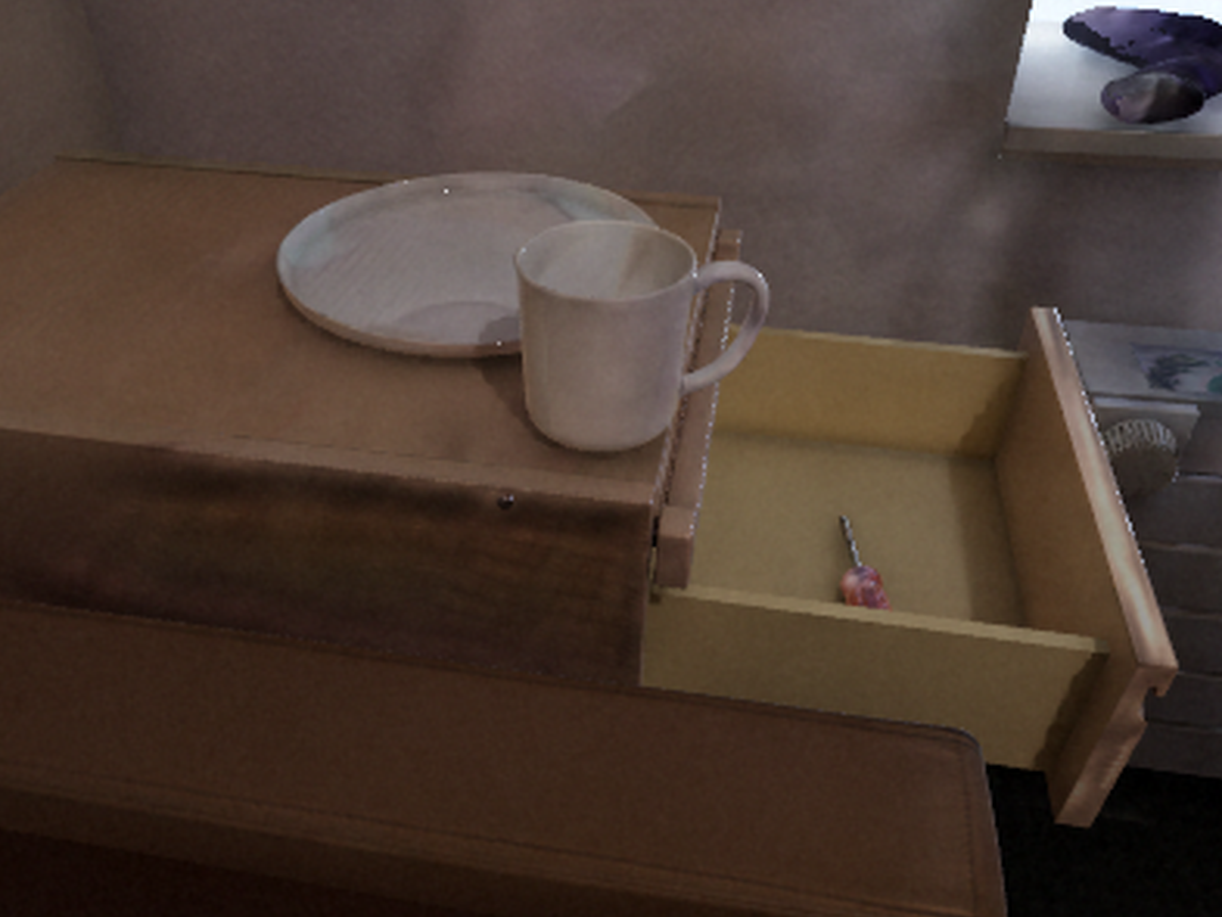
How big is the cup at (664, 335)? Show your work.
Physical size ≈ 12.6 cm
Edges: (519, 335), (758, 335)
Size in the image = 758 - 519 = 239 px
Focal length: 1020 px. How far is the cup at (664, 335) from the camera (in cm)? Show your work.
Distance = focal length × physical size / size in the image = 1020 × 12.6 / 239 = 53.8 cm
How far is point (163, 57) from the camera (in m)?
0.934
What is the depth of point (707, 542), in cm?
77.8
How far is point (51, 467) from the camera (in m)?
0.575
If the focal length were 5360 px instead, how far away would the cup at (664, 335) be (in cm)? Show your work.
Distance = focal length × physical size / size in the image = 5360 × 12.6 / 239 = 282.6 cm
